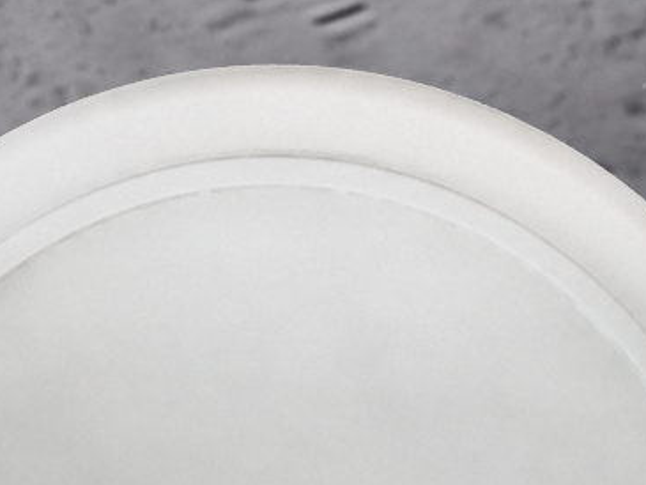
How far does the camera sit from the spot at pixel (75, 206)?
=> Approximately 0.115 m.
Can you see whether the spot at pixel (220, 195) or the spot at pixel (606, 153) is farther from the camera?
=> The spot at pixel (606, 153), by depth.
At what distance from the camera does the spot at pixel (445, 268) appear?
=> Depth: 0.116 m.
